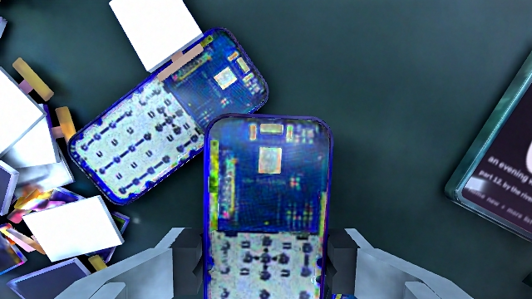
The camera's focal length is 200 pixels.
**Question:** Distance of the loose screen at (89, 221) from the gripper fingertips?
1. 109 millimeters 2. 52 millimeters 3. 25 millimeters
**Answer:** 1.

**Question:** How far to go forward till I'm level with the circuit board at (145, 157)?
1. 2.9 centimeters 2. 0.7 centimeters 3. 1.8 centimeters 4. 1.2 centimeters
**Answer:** 1.

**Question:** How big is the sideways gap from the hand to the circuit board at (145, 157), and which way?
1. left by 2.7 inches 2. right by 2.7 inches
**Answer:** 1.

